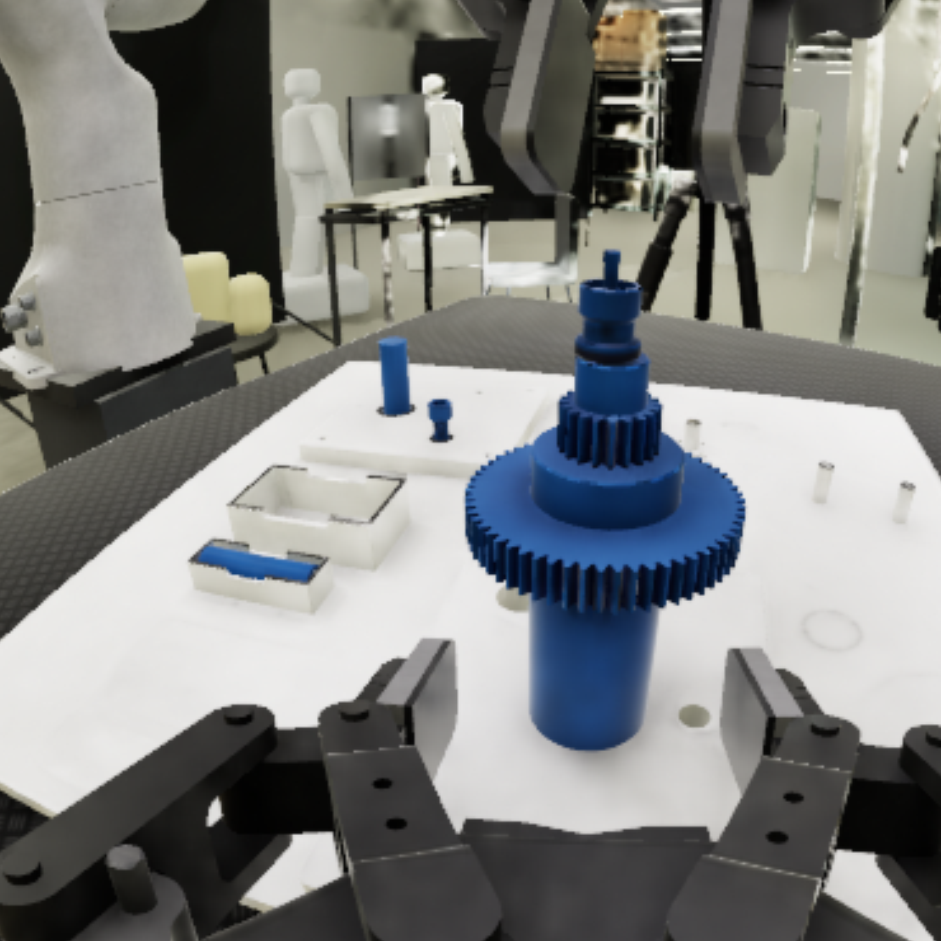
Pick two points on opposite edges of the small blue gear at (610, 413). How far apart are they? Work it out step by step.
Physical size: about 2.1 cm
Opposite edges: (610, 364), (610, 470)
Apparent size = 470 - 364 = 106 px
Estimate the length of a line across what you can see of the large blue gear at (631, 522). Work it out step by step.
Physical size: about 5.8 cm
Opposite edges: (465, 515), (744, 528)
Apparent size = sqrt((744 - 465)^2 + (528 - 515)^2) = 279 px
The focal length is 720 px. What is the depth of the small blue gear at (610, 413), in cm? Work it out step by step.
Distance = focal length * physical size / apparent size = 720 * 2.1 / 106 = 14.3 cm
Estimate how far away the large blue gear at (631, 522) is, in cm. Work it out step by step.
Distance = focal length * physical size / apparent size = 720 * 5.8 / 279 = 15.0 cm
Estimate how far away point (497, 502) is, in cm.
15.4
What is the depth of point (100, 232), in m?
0.45
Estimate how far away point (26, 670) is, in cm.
20.6
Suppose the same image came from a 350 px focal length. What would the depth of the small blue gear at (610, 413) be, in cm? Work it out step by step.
Distance = focal length * physical size / apparent size = 350 * 2.1 / 106 = 6.9 cm
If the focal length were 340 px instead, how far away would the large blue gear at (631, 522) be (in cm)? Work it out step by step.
Distance = focal length * physical size / apparent size = 340 * 5.8 / 279 = 7.1 cm
